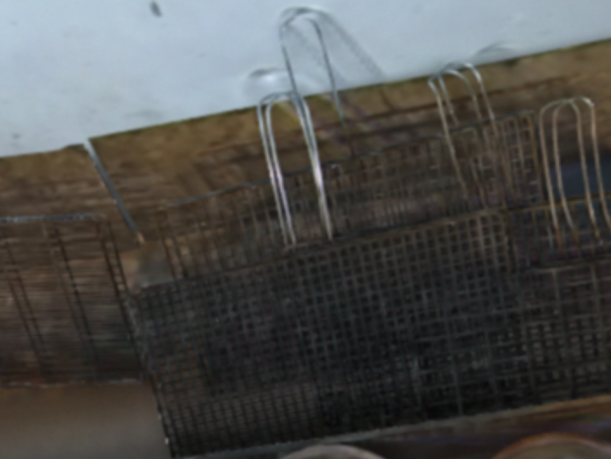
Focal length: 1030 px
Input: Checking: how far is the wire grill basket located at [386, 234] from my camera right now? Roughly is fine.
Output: Approximately 102 cm
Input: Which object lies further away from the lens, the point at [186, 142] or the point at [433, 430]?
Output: The point at [186, 142]
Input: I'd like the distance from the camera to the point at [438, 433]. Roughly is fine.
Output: Approximately 85 cm
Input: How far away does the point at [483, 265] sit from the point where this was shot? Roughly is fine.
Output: Approximately 104 cm
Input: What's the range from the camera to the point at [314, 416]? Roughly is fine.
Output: Approximately 111 cm
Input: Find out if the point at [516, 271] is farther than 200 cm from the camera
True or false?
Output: False
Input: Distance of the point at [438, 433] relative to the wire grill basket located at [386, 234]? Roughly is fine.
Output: Approximately 24 cm
